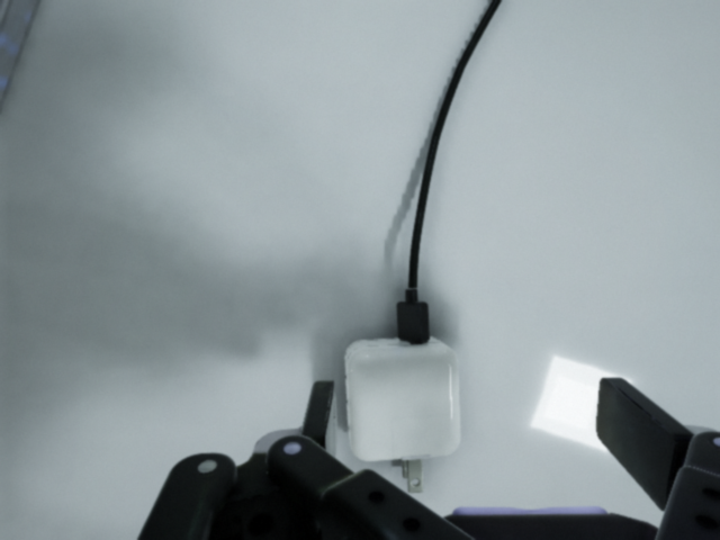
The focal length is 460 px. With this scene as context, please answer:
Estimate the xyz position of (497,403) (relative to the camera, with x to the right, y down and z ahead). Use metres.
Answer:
(0.064, 0.062, 0.211)

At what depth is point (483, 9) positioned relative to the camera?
0.689 ft

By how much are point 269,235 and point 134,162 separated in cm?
6.6

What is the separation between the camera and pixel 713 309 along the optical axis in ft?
0.717

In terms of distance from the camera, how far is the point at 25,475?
0.640 ft

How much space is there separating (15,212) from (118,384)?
0.280 feet

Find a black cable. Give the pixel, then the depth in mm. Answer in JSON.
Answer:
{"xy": [414, 260], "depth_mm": 191}

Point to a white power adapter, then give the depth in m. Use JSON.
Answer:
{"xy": [411, 425], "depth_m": 0.179}

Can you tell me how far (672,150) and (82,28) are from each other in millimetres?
272

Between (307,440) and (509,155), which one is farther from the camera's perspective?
(509,155)

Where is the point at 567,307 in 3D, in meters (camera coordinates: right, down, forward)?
(0.097, 0.018, 0.213)

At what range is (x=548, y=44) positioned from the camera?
0.212m

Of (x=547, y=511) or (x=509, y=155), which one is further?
(x=509, y=155)

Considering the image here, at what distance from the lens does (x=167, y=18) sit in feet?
0.652

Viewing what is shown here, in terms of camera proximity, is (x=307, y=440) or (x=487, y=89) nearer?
(x=307, y=440)

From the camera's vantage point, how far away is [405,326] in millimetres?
193

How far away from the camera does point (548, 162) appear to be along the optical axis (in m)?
0.213

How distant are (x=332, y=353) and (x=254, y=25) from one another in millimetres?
150

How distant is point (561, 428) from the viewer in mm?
213
